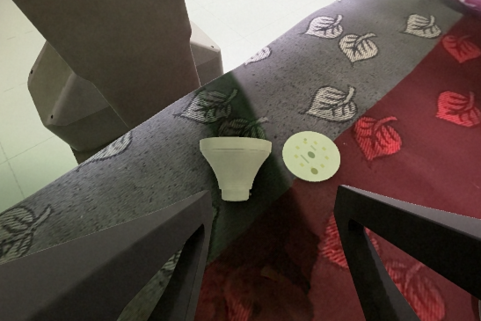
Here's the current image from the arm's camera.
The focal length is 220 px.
In reality, the pale green disc is 5.6 cm wide.
The pale green disc lies at roughly 20.8 cm from the camera.
